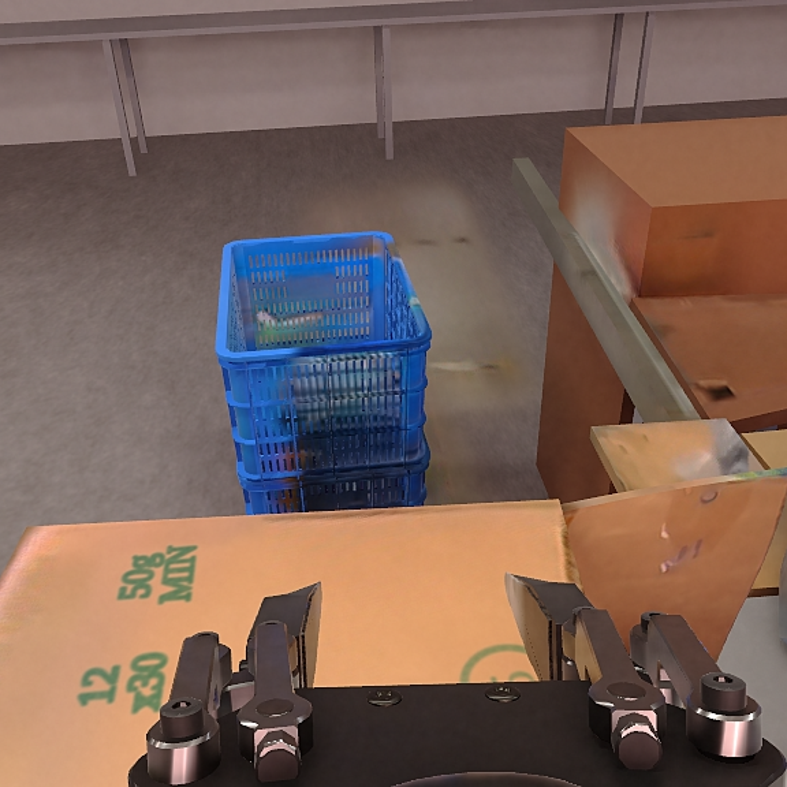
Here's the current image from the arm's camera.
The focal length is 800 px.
The image puts the spot at <459, 645> at a depth of 36.6 cm.
The spot at <554, 519> is positioned to the gripper's right.
To reach the spot at <459, 645>, the hand has to go right.
